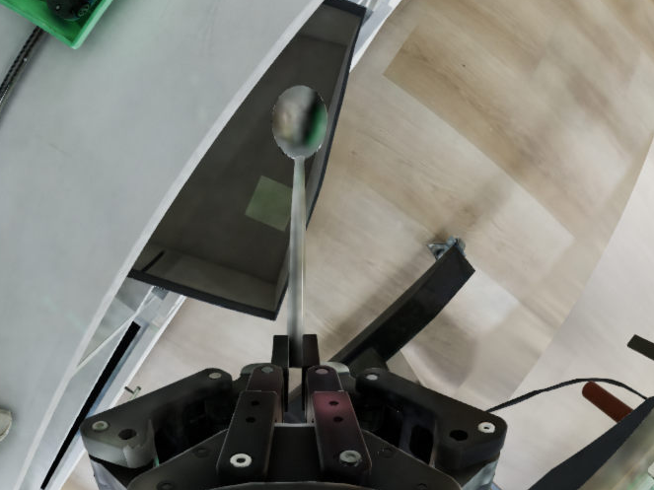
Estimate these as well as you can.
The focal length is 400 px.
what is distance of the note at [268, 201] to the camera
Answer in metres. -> About 0.447 m.
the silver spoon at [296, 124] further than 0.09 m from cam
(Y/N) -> Y.
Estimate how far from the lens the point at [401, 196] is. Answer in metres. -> About 0.865 m.
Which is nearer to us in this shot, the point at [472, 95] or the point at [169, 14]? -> The point at [169, 14].
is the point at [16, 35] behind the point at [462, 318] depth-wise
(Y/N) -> N.
